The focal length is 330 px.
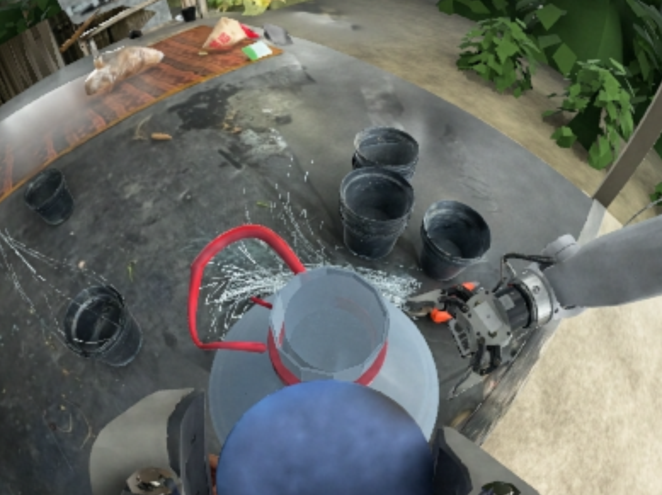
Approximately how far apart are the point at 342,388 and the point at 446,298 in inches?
13.08

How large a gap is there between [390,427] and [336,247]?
636mm

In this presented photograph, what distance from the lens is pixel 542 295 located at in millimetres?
349

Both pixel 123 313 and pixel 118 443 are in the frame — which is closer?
pixel 118 443

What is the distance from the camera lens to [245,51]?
1417mm

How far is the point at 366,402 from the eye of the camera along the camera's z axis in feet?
0.295

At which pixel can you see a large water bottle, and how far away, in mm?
[359, 334], 155 mm

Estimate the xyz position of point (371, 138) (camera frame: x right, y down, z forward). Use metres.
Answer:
(0.100, -0.260, 0.756)

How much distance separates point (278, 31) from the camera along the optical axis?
5.072ft

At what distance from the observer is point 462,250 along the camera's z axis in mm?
706

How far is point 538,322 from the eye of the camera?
0.354 meters

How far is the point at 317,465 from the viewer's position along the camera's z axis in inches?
3.08

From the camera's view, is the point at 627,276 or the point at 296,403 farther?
the point at 627,276

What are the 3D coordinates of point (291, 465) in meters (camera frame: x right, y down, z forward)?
(-0.010, 0.061, 0.078)

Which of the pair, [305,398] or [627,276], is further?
[627,276]

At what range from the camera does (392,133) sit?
2.455ft

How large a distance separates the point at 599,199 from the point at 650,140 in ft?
1.008

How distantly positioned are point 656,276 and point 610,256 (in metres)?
0.061
